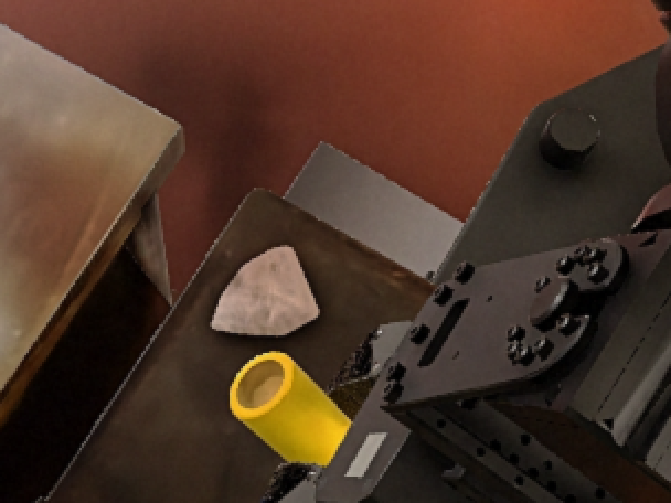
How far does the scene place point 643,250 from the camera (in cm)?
26.5

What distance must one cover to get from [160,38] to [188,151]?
0.175 meters

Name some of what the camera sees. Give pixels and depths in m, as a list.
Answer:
- pinkish white wedge (277, 301): 0.717 m

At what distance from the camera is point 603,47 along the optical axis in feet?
6.017

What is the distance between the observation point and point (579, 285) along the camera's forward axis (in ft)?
0.889

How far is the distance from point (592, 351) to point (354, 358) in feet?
0.814

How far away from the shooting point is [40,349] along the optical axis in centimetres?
75.0

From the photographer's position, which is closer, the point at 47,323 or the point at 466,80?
the point at 47,323

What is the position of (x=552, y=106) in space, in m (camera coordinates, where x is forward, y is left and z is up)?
(1.462, -0.236, 0.158)

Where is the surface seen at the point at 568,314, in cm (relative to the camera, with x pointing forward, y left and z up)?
(26.0, -4.4, -1.2)

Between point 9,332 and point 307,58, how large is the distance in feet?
3.668

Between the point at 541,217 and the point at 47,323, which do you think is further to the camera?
the point at 541,217

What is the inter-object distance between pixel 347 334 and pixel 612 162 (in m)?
0.789

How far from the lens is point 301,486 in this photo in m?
0.452

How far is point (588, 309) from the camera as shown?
0.935 ft

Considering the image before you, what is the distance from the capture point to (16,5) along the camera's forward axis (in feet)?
5.882

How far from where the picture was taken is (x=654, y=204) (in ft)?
0.929
